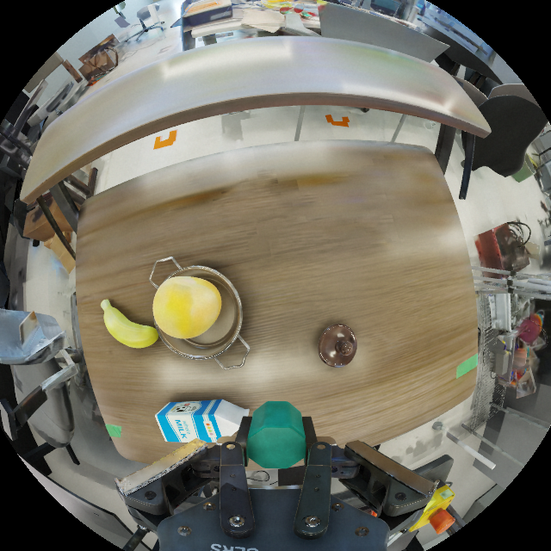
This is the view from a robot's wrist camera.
The green block at <268, 440> is at a depth of 10.6 cm.
The shiny brown knobbed disc at <339, 343> is at a depth of 21.5 cm.
The yellow banana at <150, 335> is at a depth of 21.6 cm.
